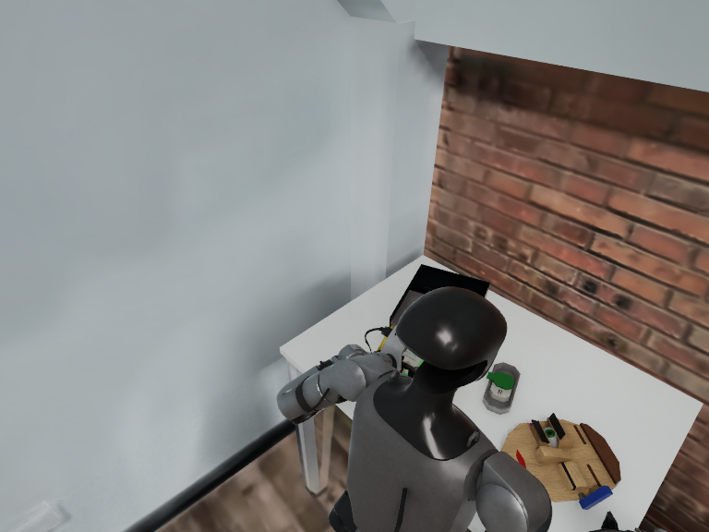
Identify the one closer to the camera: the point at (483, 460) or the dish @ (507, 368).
point at (483, 460)
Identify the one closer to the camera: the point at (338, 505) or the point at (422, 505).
point at (422, 505)
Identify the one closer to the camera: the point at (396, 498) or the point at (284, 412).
point at (396, 498)
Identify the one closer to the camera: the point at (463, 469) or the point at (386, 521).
point at (463, 469)
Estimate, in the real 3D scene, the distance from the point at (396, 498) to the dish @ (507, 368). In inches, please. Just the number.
22.7
